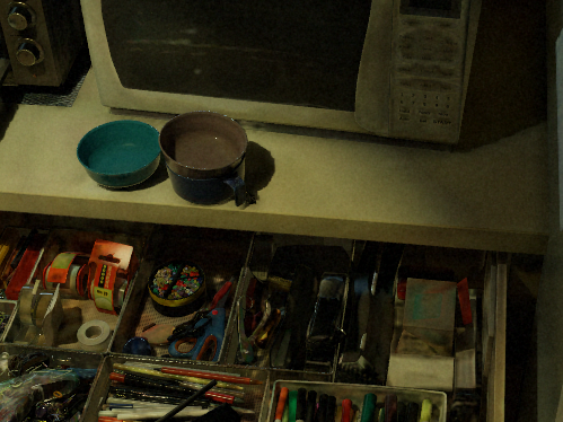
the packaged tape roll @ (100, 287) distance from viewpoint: 155 centimetres
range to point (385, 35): 137 centimetres
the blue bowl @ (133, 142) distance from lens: 153 centimetres
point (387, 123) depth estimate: 148 centimetres
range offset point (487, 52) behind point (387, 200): 24 centimetres
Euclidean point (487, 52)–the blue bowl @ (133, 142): 57 centimetres
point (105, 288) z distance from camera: 155 centimetres
